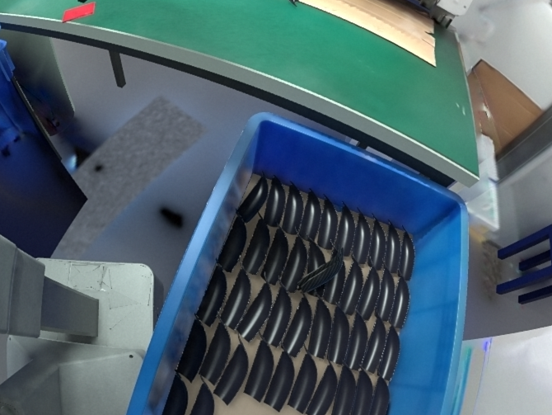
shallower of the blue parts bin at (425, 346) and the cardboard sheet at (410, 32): The blue parts bin.
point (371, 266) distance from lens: 21 in.
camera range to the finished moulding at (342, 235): 22 in.
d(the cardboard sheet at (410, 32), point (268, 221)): 23 in.
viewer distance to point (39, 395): 16 in.
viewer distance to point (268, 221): 22 in.
